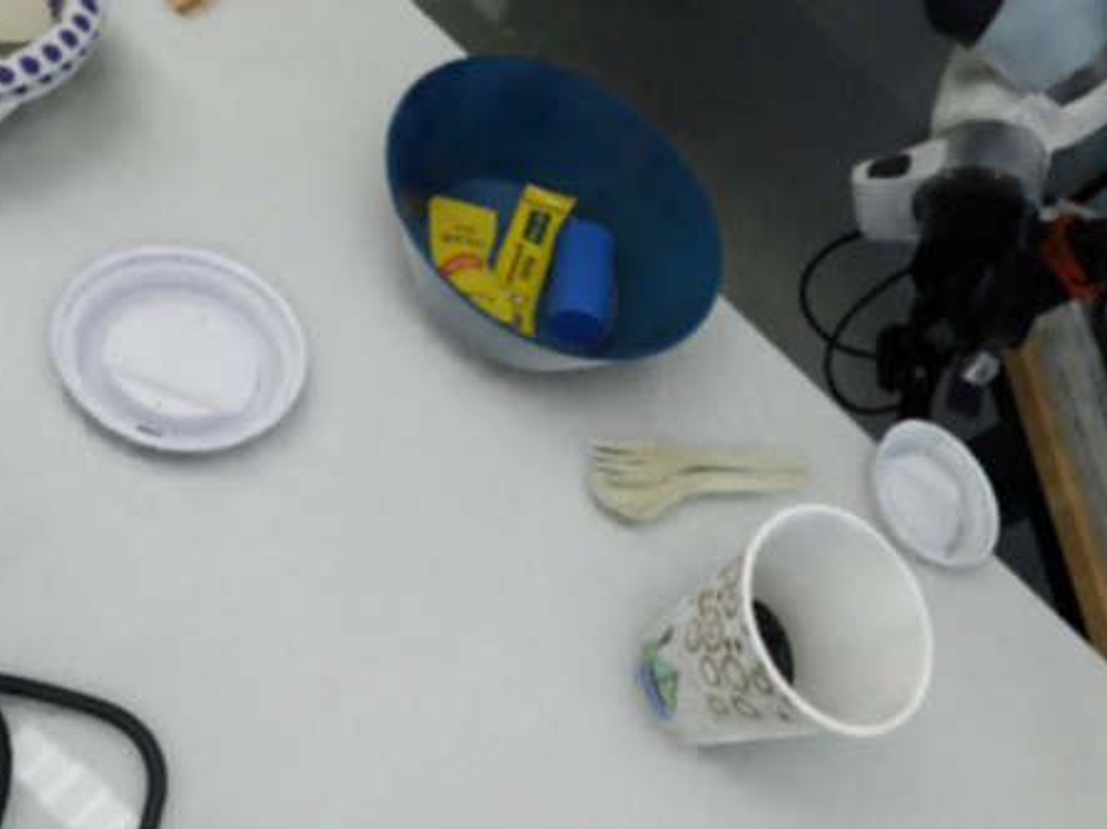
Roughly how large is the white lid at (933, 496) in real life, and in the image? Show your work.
Real size ≈ 9.1 cm
Edge pixels: (881, 444), (990, 553)
Size in the image = sqrt((990 - 881)^2 + (553 - 444)^2) = 154 px
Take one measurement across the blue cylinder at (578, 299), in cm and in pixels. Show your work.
Real size ≈ 6.7 cm
Edge pixels: (573, 344), (587, 221)
Size in the image = sqrt((587 - 573)^2 + (344 - 221)^2) = 124 px
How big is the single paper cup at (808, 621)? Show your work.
Real size ≈ 11.9 cm
Edge pixels: (650, 629), (928, 616)
Size in the image = sqrt((928 - 650)^2 + (629 - 616)^2) = 278 px
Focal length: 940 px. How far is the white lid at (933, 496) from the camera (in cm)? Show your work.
Distance = focal length * real size / size in the image = 940 * 9.1 / 154 = 55.5 cm
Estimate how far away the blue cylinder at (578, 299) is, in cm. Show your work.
Distance = focal length * real size / size in the image = 940 * 6.7 / 124 = 50.8 cm
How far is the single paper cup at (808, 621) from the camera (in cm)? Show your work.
Distance = focal length * real size / size in the image = 940 * 11.9 / 278 = 40.2 cm
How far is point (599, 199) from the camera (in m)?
0.53
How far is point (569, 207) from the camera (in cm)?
52.9
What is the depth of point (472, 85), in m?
0.47
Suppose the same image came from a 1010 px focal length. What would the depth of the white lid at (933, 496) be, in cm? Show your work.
Distance = focal length * real size / size in the image = 1010 * 9.1 / 154 = 59.7 cm
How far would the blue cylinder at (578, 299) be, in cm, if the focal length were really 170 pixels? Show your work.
Distance = focal length * real size / size in the image = 170 * 6.7 / 124 = 9.2 cm
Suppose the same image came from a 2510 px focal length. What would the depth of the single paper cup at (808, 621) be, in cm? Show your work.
Distance = focal length * real size / size in the image = 2510 * 11.9 / 278 = 107.4 cm
